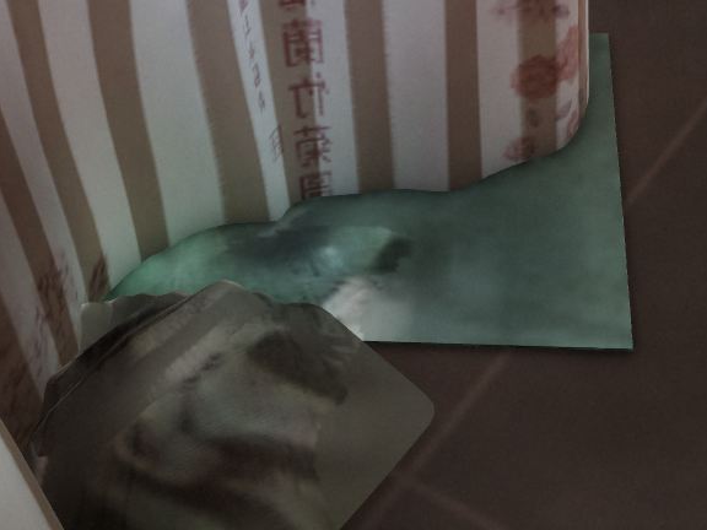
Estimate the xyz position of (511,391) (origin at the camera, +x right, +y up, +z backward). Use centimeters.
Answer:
(9.7, -7.8, -67.3)

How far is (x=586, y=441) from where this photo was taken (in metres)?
0.642

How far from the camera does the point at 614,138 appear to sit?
842mm

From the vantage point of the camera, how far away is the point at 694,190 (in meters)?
0.796

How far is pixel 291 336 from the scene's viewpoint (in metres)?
0.708

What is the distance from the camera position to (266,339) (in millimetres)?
707

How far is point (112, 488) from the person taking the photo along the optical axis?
2.072ft

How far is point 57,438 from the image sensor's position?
24.68 inches

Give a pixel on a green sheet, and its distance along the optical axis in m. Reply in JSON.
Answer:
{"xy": [514, 282], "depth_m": 0.737}

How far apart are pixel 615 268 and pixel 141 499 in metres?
0.346

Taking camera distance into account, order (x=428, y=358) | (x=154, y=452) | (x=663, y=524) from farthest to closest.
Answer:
1. (x=428, y=358)
2. (x=154, y=452)
3. (x=663, y=524)

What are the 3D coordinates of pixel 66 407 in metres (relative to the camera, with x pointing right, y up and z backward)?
(-0.164, -0.082, -0.629)

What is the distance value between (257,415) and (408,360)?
105 mm

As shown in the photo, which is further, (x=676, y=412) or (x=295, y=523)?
(x=676, y=412)

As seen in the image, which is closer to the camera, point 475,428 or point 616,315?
point 475,428

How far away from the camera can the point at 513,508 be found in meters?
0.612

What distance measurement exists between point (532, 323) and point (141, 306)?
0.836 ft

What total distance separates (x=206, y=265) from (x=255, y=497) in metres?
0.213
